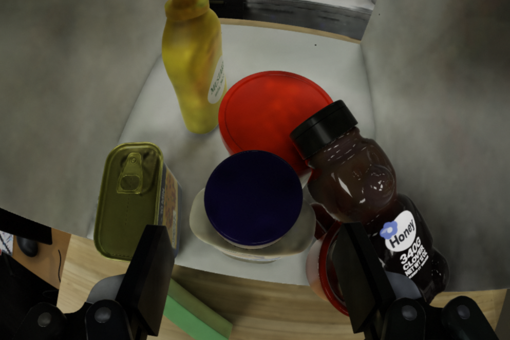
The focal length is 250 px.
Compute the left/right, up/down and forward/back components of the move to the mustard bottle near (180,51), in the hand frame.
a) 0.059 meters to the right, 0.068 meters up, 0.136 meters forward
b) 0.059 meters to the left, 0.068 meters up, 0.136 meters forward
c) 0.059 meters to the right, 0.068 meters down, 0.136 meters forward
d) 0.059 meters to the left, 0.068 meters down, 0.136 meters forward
b
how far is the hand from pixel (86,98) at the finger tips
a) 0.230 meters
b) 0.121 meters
a
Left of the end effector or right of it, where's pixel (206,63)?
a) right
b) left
b
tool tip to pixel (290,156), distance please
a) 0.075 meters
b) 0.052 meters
a
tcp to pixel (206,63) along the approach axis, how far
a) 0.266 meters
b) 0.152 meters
b
